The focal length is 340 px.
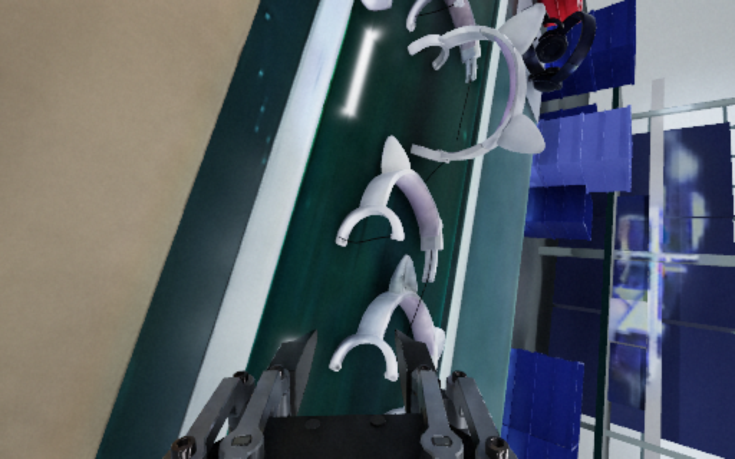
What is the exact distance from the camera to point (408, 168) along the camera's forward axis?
0.384 metres

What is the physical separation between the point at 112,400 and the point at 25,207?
0.112 metres

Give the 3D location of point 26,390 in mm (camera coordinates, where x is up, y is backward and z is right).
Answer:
(-78, -162, -164)

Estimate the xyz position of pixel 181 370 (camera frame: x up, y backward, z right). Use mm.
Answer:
(-92, -220, -121)

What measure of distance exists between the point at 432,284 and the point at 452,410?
0.380 meters

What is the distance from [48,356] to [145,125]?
5.18 inches

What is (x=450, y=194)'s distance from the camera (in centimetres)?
53.8

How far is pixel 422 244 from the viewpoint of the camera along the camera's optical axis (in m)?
0.454

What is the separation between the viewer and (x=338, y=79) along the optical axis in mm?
338

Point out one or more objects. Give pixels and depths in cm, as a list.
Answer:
- cat ear headband (373, 192): 33.9 cm

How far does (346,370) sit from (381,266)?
4.76 inches

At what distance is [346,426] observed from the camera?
10.2 cm

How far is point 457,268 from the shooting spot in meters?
0.538

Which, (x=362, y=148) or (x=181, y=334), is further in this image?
(x=362, y=148)

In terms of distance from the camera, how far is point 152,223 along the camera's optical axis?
0.203 m

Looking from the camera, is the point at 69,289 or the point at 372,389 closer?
the point at 69,289

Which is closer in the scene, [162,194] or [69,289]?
[69,289]

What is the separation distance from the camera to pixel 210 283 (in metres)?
0.233
